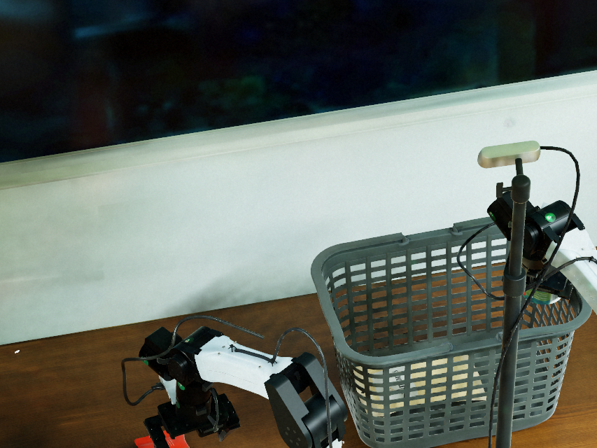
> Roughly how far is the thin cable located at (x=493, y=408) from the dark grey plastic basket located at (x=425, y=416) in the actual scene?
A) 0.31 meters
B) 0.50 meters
B
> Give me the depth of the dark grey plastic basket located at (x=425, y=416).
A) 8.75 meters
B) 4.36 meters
B
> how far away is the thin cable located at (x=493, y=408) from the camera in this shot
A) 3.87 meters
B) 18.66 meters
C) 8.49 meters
A
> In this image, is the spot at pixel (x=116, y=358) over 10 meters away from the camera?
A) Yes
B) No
B
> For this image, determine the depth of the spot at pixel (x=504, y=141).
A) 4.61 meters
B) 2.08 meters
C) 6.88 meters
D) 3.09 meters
A
